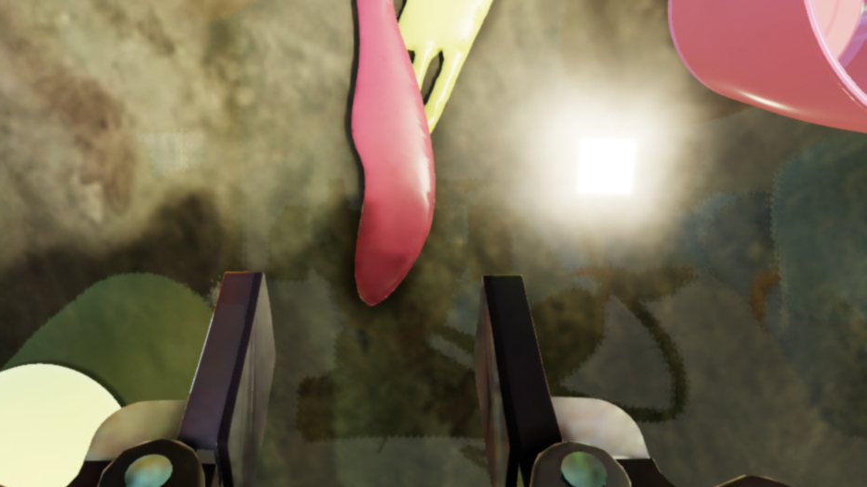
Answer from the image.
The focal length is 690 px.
Query: What is the current distance between the fingertips and the pink utensil? I need it in mm.
Result: 78
Query: How far laterally do the gripper fingers have to travel to be aligned with the point at (634, 142)? I need it in mm.
Result: right 74
Query: L/R offset to the point at (224, 157) from the tips? I need it in mm.
Result: left 47
Query: Which way is the point at (52, 283) from the gripper, left or right?
Result: left
